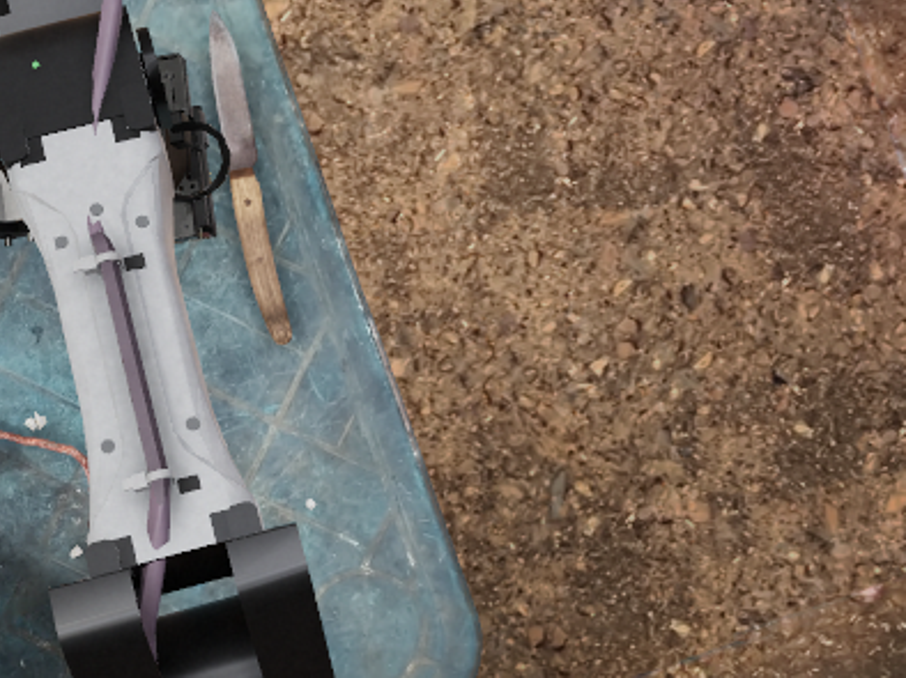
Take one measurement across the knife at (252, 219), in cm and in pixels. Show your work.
True span: about 20.6 cm
Edges: (212, 9), (277, 344)
Span in pixels = sqrt((277 - 212)^2 + (344 - 9)^2) = 341 px
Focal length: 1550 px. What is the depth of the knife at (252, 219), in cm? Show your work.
Depth = focal length * true span / span in pixels = 1550 * 20.6 / 341 = 93.6 cm
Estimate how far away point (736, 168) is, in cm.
175.2
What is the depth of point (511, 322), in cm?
171.5
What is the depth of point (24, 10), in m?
0.690
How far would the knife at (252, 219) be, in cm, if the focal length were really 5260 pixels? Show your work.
Depth = focal length * true span / span in pixels = 5260 * 20.6 / 341 = 317.8 cm
